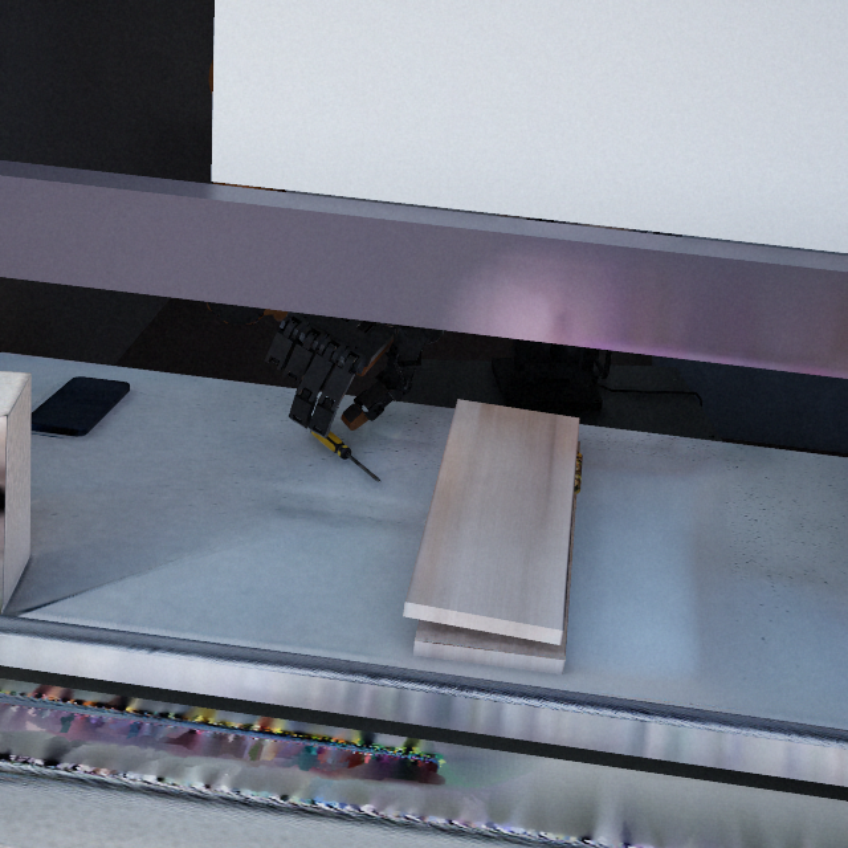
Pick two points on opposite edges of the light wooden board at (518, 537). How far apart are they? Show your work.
Real size ≈ 17.2 cm
Edges: (425, 525), (573, 545)
Size in pixels = √((573 − 425)² + (545 − 525)²) = 149 px
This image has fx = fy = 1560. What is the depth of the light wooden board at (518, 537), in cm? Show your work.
Distance = focal length × real size / size in pixels = 1560 × 17.2 / 149 = 180.1 cm
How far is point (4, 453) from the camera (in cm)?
157.9
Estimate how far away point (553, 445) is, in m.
2.021
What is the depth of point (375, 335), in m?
2.027
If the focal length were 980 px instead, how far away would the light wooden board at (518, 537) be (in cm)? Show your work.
Distance = focal length × real size / size in pixels = 980 × 17.2 / 149 = 113.1 cm
